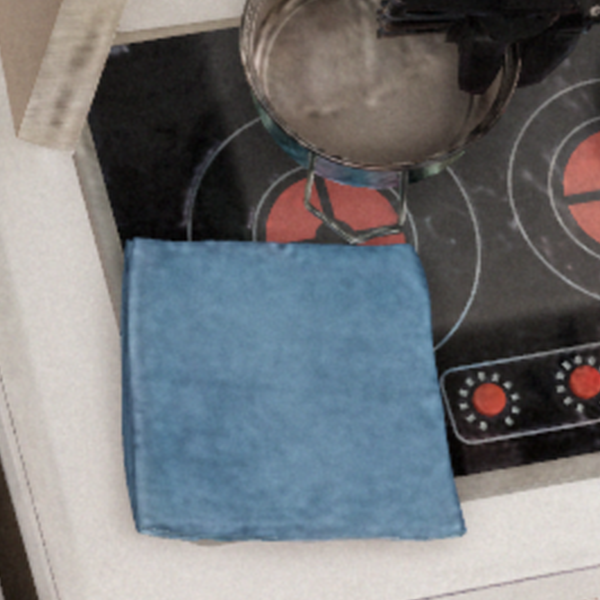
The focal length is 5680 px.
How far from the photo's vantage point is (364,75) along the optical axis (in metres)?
2.025

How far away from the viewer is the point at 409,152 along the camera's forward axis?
79.35 inches

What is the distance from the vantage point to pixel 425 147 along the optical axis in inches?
79.40

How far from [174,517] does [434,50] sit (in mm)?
197

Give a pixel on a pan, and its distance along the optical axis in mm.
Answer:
(353, 118), 2018 mm

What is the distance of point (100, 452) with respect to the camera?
1.989m

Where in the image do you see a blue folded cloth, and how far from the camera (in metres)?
(242, 416), 1.993 metres

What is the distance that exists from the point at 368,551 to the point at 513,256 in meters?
0.128

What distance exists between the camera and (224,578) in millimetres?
1980

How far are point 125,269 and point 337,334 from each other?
79mm

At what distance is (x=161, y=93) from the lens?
2044 millimetres

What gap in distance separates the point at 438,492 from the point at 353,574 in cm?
4.2

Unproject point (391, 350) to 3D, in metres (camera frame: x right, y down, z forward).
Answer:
(0.032, 0.018, 2.014)

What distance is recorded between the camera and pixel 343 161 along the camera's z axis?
77.87 inches

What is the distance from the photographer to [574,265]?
2049mm

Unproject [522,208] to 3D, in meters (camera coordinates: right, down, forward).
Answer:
(0.080, -0.033, 2.054)
